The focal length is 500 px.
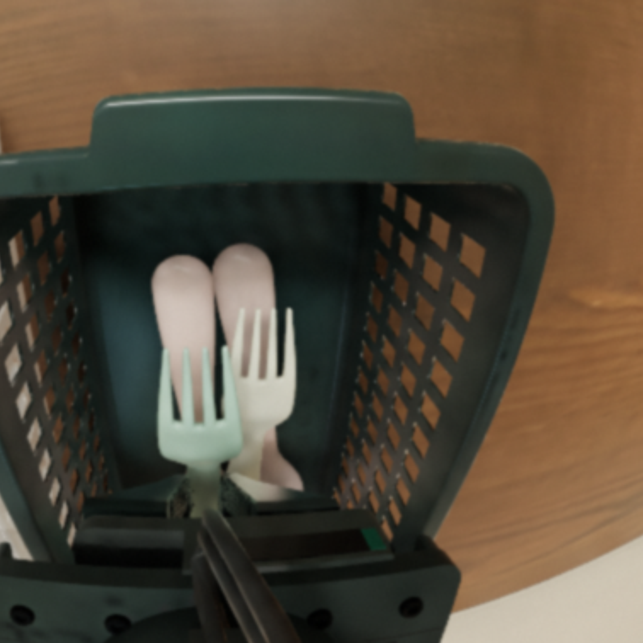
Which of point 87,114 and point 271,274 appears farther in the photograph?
point 271,274

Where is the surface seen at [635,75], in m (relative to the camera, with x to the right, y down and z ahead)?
(0.153, -0.106, 0.181)

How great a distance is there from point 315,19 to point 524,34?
0.279 feet

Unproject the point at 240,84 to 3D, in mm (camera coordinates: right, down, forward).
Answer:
(-23, -77, 148)

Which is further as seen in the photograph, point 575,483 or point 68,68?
point 575,483

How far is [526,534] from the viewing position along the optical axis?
367mm

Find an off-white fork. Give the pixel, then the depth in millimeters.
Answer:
[261, 395], 169 millimeters

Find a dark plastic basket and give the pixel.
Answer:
[221, 189]

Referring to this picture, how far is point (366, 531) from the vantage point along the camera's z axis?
0.339 feet

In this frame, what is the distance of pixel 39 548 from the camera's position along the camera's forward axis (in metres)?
0.116

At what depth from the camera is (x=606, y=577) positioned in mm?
444

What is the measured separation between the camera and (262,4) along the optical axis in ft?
0.446

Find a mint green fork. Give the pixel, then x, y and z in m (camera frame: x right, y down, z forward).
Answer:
[208,439], at (-0.032, 0.035, 0.140)

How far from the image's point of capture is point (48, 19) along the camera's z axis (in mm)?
119

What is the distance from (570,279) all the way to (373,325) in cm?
10.8

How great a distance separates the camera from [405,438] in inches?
6.24

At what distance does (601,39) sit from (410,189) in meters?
0.130

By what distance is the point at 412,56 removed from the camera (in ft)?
0.515

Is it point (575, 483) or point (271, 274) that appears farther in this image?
point (575, 483)

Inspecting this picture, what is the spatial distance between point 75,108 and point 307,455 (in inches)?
7.25
